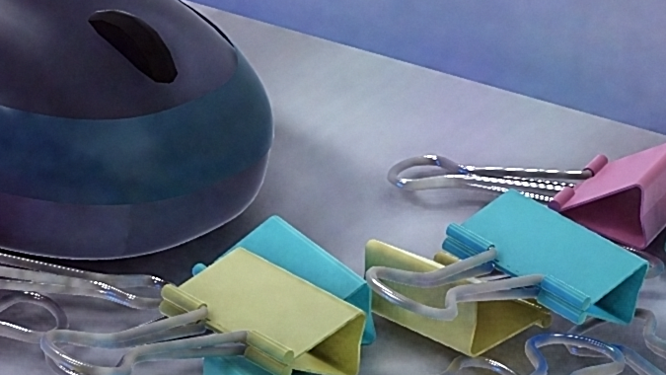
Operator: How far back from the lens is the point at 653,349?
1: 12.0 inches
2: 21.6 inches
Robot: 2
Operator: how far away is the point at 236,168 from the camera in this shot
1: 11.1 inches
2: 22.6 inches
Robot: 2
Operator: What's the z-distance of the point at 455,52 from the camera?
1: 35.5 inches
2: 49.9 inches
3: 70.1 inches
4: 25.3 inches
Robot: 4
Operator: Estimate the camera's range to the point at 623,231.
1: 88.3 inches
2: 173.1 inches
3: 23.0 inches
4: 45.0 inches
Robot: 3
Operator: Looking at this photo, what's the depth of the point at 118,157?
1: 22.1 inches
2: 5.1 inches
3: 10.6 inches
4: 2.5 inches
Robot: 1
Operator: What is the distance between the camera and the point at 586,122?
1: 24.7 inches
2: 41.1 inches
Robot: 1
